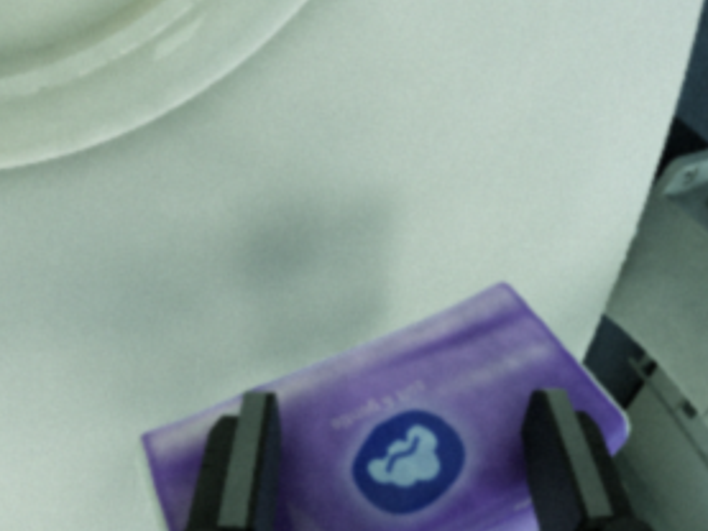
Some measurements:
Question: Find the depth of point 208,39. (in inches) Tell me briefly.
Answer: Measured from the camera, point 208,39 is 4.3 in away.

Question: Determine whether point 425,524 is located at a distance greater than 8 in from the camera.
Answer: No

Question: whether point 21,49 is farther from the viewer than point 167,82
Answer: No

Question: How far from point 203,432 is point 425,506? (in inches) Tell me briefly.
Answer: Point 425,506 and point 203,432 are 2.3 in apart.

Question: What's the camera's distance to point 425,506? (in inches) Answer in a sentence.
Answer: Relative to the camera, point 425,506 sits at a depth of 4.6 in.

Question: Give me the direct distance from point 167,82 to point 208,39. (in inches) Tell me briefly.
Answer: As the crow flies, point 167,82 to point 208,39 is 0.5 in.

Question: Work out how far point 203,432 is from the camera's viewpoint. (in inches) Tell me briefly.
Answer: Looking through the camera, point 203,432 is about 5.2 in away.

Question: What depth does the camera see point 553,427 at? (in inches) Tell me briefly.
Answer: The image puts point 553,427 at a depth of 4.3 in.

